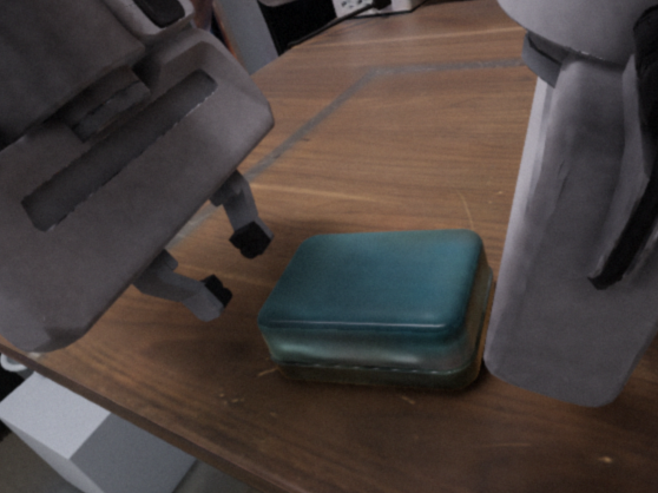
Prompt: Is the teal box at column 379, row 314 in excess of 500 millimetres from the lens? Yes or no?
Response: no

Prompt: depth from camera for the spot at pixel column 119, row 10
Report lengths in mm. Just the number.
Response: 273

Prompt: What's the camera's distance to the spot at pixel column 455, row 267 (mm)? Just the number.
Response: 272

Prompt: What is the depth value of the spot at pixel column 476, row 173 (mm)? Just the number.
Response: 416

Prompt: Tell me the distance between the camera and the spot at pixel column 594, row 26. Report lengths in mm. Just the number.
Response: 140

